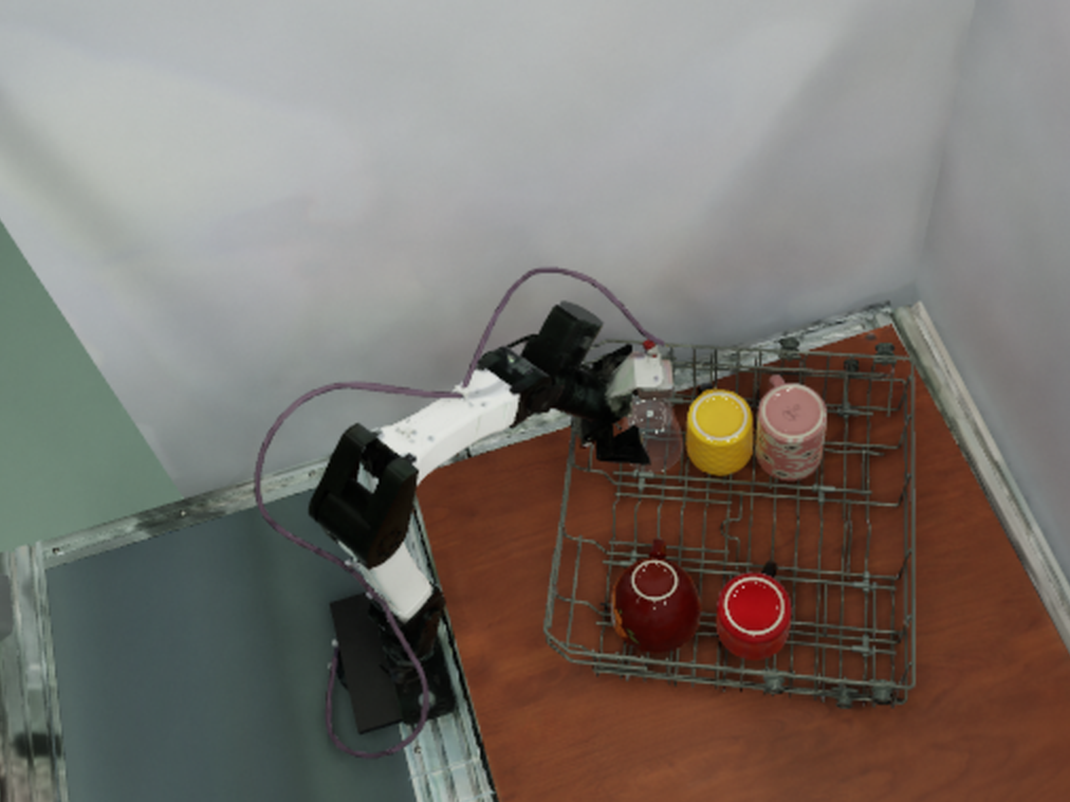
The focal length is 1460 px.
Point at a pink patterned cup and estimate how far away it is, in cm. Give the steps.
Pixel: (804, 411)
Opposite edges: (757, 424), (824, 433)
Size in pixels = √((824 - 757)² + (433 - 424)²) = 68 px
Actual size ≈ 8.3 cm
Distance = focal length · actual size / size in pixels = 1460 · 8.3 / 68 = 178.2 cm
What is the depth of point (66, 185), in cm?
149.8
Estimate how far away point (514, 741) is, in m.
1.789
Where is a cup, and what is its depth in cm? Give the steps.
Pixel: (643, 608)
Opposite edges: (624, 569), (691, 636)
Size in pixels = √((691 - 624)² + (636 - 569)²) = 95 px
Actual size ≈ 11.5 cm
Distance = focal length · actual size / size in pixels = 1460 · 11.5 / 95 = 176.7 cm
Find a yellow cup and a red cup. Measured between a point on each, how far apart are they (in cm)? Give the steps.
Yellow cup: at (717, 424), depth ≈ 187.2 cm
Red cup: at (749, 606), depth ≈ 173.2 cm
Offset across the image ≈ 20.9 cm
Depth offset = 187.2 - 173.2 = 14.0 cm
Total distance = √(offset across the image² + depth offset²) = √(20.9² + 14.0²) = 25.2 cm
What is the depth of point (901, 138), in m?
1.774
